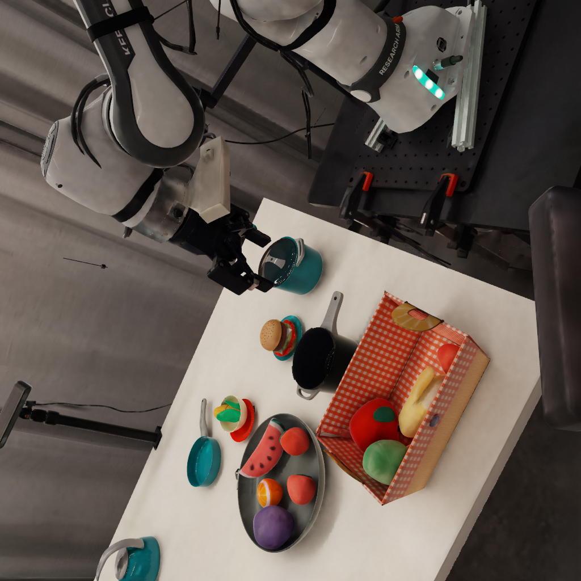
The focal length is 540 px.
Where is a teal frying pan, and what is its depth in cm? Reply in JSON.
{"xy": [205, 472], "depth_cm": 128.1}
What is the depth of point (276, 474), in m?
1.077
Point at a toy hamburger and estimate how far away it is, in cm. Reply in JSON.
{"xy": [272, 337], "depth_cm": 112.4}
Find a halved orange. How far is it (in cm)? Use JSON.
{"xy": [270, 491], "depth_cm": 101.8}
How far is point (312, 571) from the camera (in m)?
0.938
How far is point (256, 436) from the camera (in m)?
1.125
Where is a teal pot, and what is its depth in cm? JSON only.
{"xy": [303, 282], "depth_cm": 113.7}
